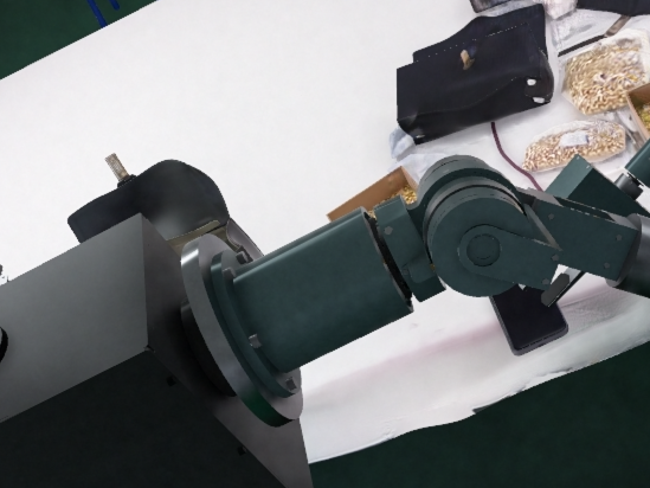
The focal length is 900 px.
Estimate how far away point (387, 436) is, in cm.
132.9
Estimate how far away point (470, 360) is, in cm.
125.7
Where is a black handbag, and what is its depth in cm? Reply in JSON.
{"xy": [512, 69], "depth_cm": 143.9}
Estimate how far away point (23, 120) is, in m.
2.266
